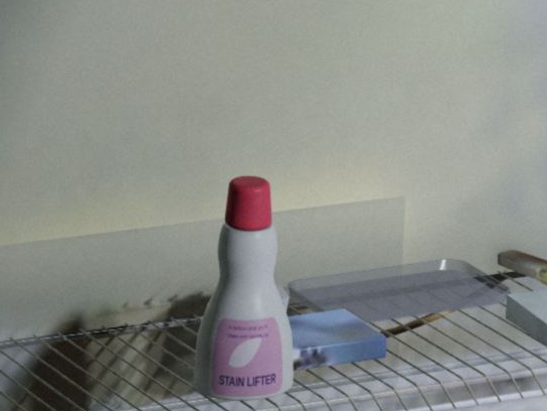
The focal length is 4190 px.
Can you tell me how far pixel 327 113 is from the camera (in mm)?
4449

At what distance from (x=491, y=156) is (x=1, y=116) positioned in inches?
23.06

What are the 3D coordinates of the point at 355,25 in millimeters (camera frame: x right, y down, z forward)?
(87, -190, 4432)

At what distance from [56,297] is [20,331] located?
52mm

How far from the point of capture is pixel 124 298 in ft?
14.46

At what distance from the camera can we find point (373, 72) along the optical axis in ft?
14.63

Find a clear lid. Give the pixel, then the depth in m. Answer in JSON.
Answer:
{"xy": [392, 295], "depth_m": 4.463}

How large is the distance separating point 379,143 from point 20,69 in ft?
1.43

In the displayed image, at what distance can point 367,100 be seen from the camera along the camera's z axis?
14.653 feet

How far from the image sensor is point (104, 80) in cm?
431.9

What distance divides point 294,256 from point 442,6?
310 millimetres

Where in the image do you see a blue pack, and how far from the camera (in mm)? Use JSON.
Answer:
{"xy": [330, 344], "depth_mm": 4242}

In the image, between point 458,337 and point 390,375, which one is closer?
point 390,375

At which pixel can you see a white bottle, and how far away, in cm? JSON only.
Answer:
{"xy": [249, 362], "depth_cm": 413.1}

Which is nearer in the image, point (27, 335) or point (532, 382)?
point (27, 335)

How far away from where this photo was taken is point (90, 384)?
4.42 m

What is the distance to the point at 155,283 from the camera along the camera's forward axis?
4.42 metres

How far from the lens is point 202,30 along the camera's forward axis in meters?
4.35

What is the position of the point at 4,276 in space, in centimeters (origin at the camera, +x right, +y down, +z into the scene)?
(-27.9, 7.3, 433.6)
